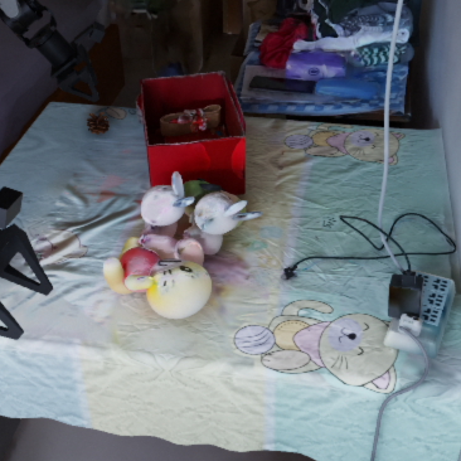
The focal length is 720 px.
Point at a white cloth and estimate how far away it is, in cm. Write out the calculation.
Position in the image: (373, 43)
Edge pixels: (296, 41), (381, 47)
Size in the image = √((381 - 296)² + (47 - 41)²) = 85 px
Real size ≈ 21.2 cm
Distance from the camera = focal length · real size / size in the image = 720 · 21.2 / 85 = 179.6 cm
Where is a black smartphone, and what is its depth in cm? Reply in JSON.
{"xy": [307, 88], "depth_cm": 170.6}
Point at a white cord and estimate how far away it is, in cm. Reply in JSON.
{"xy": [386, 154], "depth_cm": 88.9}
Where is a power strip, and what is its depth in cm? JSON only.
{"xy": [403, 334], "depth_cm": 101.5}
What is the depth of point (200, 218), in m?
1.152
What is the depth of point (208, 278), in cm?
109.4
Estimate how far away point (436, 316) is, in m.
1.037
